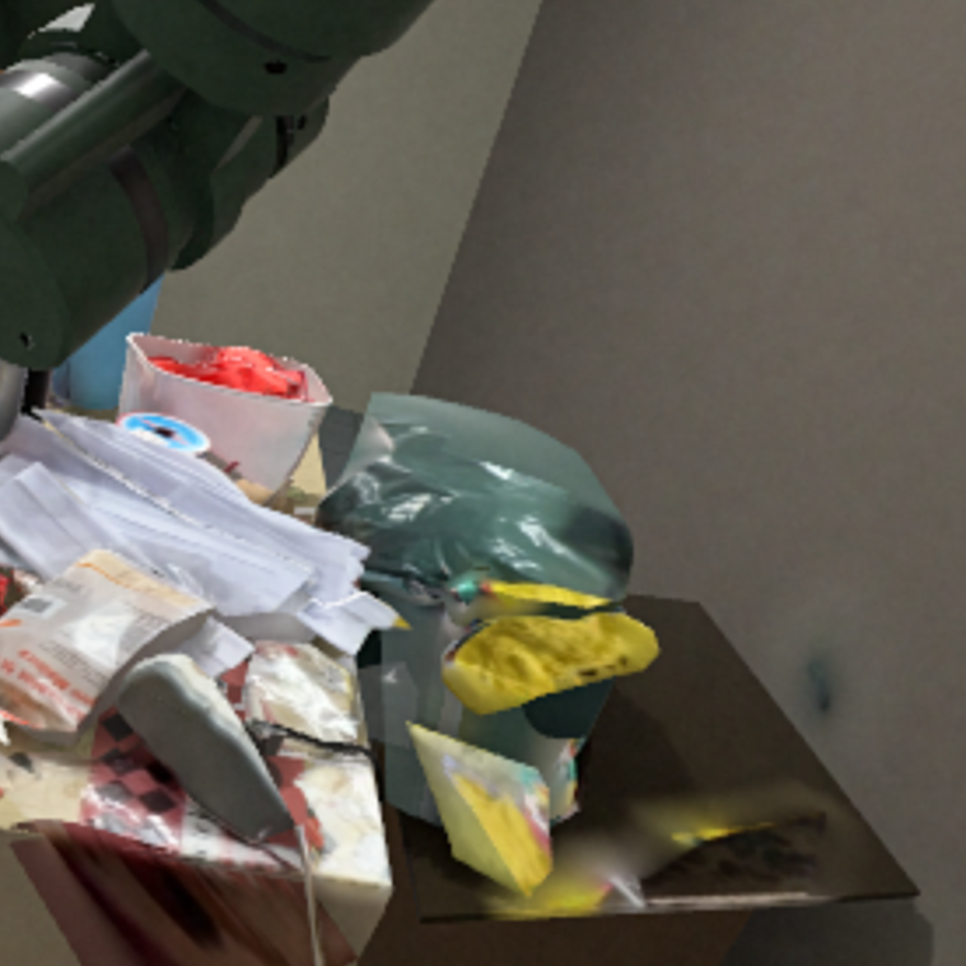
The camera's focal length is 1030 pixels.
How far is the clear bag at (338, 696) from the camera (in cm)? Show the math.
Physical span: about 11.6 cm
Edges: (245, 679), (415, 711)
Span in pixels = sqrt((415 - 245)^2 + (711 - 679)^2) = 173 px
Depth = focal length * physical span / span in pixels = 1030 * 11.6 / 173 = 69.1 cm
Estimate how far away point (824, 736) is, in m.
1.337
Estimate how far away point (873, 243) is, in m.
1.456
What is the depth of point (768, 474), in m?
1.579
